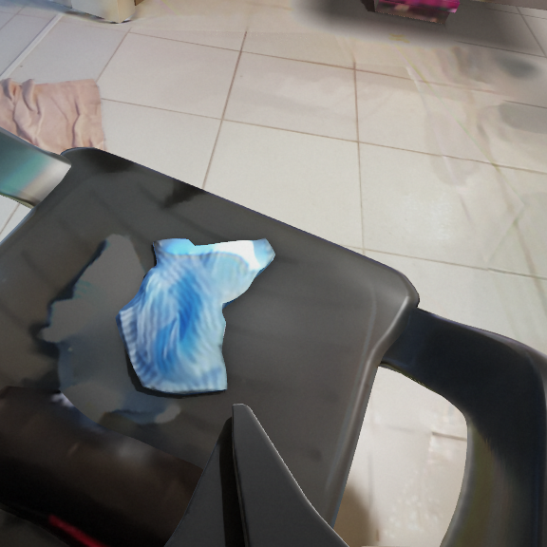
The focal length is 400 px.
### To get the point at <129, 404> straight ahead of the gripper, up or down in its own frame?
down

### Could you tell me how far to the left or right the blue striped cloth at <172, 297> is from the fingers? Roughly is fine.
left: 2 in

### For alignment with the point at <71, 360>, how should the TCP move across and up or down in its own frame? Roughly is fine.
left: 5 in; down: 5 in

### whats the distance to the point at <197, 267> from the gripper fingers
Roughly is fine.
roughly 12 in

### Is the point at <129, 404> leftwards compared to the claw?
yes

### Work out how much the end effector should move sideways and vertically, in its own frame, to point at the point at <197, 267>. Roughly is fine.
left: 1 in; down: 3 in

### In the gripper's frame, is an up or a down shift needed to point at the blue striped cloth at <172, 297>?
down

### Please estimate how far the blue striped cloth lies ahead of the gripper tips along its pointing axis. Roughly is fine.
roughly 10 in

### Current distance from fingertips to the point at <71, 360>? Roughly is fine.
roughly 12 in

